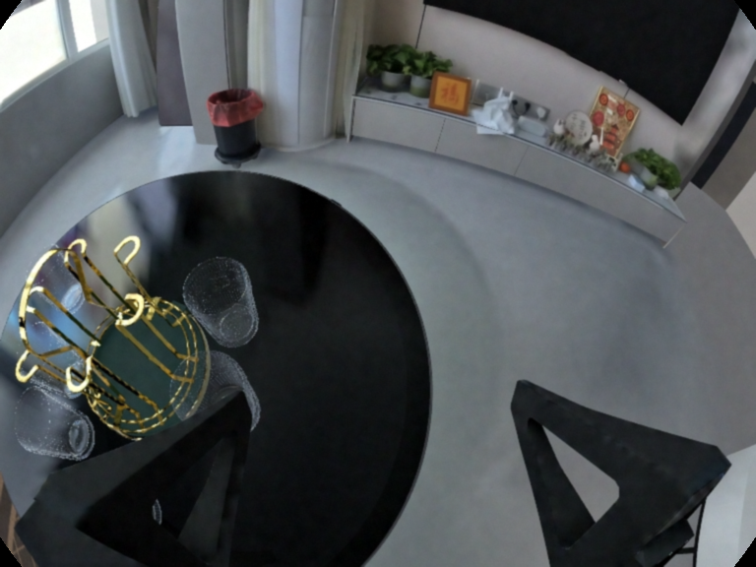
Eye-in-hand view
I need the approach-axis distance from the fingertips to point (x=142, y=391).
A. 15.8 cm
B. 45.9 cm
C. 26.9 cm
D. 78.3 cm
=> A.
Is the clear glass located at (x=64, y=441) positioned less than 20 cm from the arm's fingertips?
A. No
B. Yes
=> A.
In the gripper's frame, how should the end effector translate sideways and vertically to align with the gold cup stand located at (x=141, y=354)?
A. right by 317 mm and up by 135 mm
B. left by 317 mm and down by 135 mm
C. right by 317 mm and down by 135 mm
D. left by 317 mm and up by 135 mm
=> B.
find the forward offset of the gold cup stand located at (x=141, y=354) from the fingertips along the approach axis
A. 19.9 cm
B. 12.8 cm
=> A.
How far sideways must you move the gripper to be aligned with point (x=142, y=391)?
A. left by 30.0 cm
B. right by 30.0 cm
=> A.
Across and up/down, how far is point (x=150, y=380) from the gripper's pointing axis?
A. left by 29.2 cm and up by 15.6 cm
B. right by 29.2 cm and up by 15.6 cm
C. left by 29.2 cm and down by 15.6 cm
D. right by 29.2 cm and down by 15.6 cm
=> C.
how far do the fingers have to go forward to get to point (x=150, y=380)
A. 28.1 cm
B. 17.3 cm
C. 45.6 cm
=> B.
